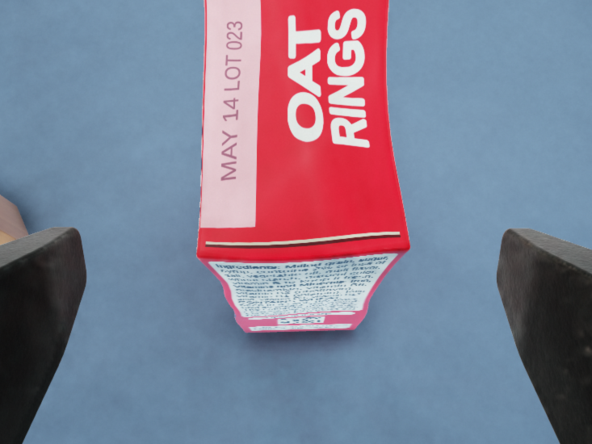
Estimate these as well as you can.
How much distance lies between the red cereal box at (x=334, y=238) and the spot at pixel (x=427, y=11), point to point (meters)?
0.193
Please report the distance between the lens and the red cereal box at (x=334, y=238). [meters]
0.107
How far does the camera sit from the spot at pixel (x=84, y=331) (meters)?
0.227
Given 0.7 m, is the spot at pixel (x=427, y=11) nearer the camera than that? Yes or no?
yes
